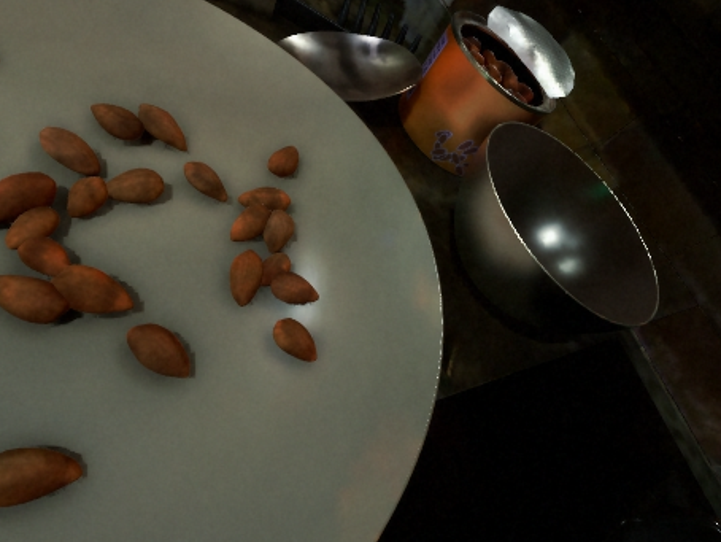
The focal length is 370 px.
- Which one is closer to the lens, the almond at x=29, y=226 or the metal mixing bowl at x=534, y=201, in this image?
= almond
- The spot at pixel x=153, y=280 — depth? Measure in centimeters. A rough figure will do. Number only.
= 12
- Could you estimate how far the spot at pixel x=491, y=418 is from the camera? Measure in centimeters. A rough figure will do. Number only.
= 17
